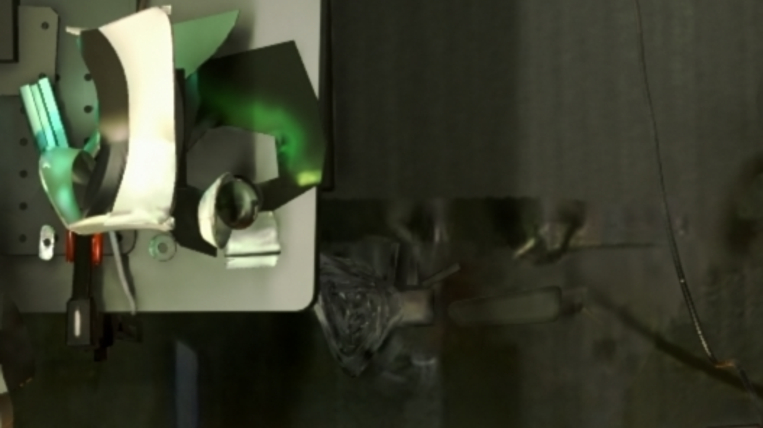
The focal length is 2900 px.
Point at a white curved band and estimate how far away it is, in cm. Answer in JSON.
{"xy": [132, 61], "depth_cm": 205.8}
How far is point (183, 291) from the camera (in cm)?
225.3
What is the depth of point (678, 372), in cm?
306.4
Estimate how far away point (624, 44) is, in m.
3.09
